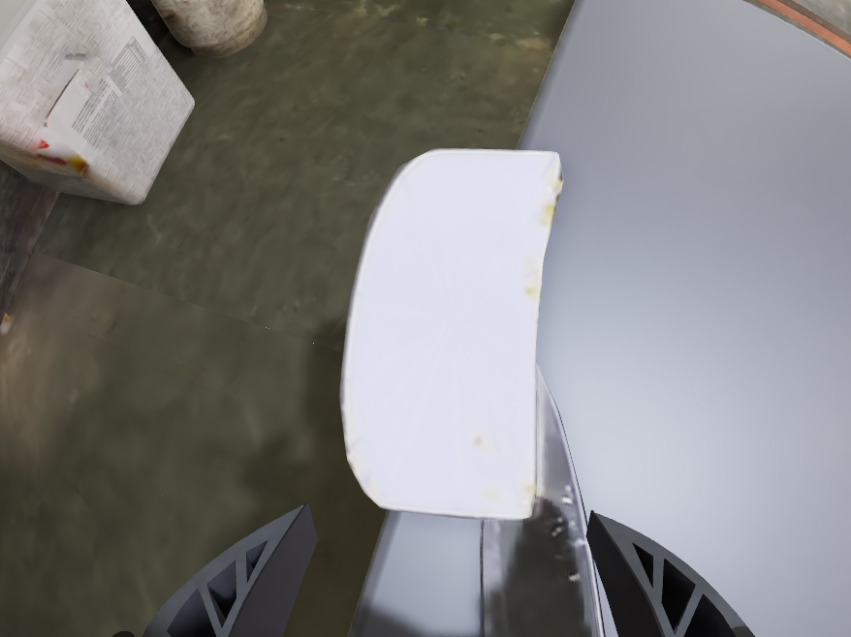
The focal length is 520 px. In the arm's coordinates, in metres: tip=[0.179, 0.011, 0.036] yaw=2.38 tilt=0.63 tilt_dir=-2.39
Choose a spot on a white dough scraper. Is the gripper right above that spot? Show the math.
White dough scraper: at (441, 290)
Going straight down, the gripper lands at: (450, 509)
Error right in the image ~ -0.003 m
Error up in the image ~ 0.079 m
Image right, in the arm's axes = (cos(yaw), sin(yaw)) = (cos(2.38), sin(2.38)) = (-0.724, 0.690)
Image up, in the arm's axes = (-sin(yaw), cos(yaw)) = (-0.690, -0.724)
Move = error right * image right + error up * image up = -0.003 * (-0.724, 0.690) + 0.079 * (-0.690, -0.724) = (-0.052, -0.059) m
New position = tip + move = (0.179, 0.011) + (-0.052, -0.059) = (0.127, -0.048) m
Length of the move = sqrt((-0.052)**2 + (-0.059)**2) = 0.079 m
Lined up (within 0.02 m)? 0.079 >= 0.02, so no
